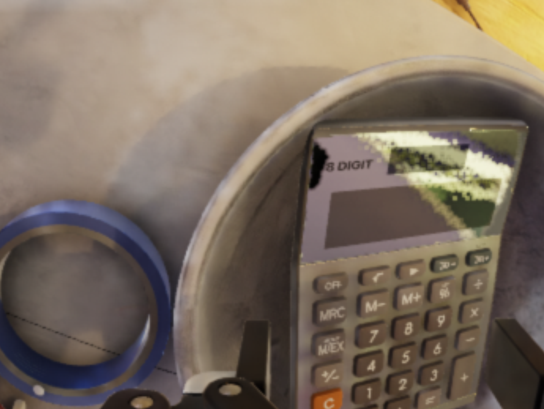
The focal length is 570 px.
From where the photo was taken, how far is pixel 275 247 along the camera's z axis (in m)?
0.26

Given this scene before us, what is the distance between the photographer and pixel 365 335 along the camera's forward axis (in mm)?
220

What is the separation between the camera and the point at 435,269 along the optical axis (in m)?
0.23

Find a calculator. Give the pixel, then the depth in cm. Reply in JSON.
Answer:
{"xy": [396, 346], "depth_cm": 23.0}

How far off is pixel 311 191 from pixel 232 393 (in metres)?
0.09

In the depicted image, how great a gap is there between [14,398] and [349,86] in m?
0.23

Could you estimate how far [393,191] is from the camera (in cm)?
20.4

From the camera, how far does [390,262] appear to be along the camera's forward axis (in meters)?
0.22

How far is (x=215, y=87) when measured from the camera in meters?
0.25

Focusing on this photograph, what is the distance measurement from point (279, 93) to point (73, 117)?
95 mm

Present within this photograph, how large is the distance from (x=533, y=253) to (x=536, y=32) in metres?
1.01

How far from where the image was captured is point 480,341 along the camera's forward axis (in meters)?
0.25

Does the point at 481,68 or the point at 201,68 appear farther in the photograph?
the point at 201,68

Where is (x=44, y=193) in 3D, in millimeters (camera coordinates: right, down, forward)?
(-105, -6, 249)

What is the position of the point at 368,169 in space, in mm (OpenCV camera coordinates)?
(33, -12, 196)

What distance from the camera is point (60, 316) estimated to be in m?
0.26
